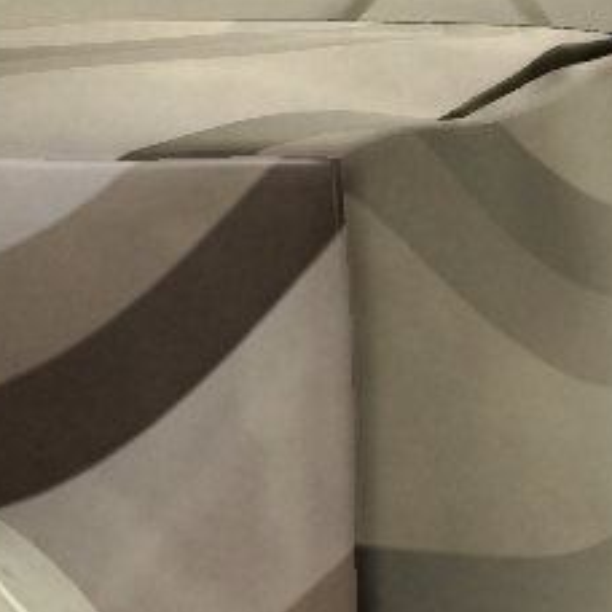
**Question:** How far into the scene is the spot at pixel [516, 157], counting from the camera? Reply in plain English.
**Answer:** The depth is 0.119 m.

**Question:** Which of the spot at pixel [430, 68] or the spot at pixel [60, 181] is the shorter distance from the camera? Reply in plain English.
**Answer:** The spot at pixel [60, 181], by the look of it.

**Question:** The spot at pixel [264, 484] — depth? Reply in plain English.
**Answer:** 0.095 m, roughly.

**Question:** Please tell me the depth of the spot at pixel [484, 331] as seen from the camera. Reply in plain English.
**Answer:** Approximately 0.112 m.

